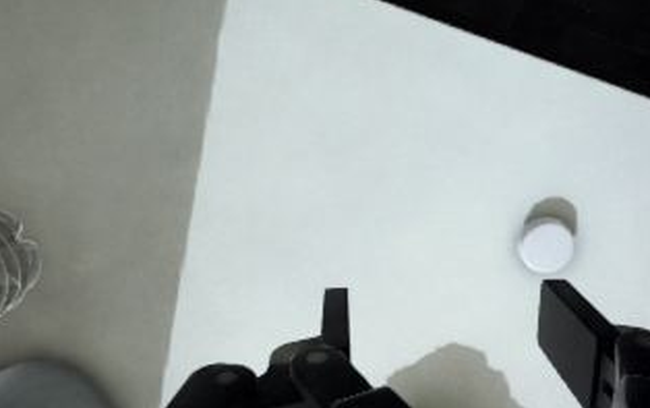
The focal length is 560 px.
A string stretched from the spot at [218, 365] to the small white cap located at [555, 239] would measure 9.2 inches.
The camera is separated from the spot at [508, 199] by 11.9 inches.
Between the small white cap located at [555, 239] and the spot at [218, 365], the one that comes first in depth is the spot at [218, 365].
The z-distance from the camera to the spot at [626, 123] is 11.4 inches.
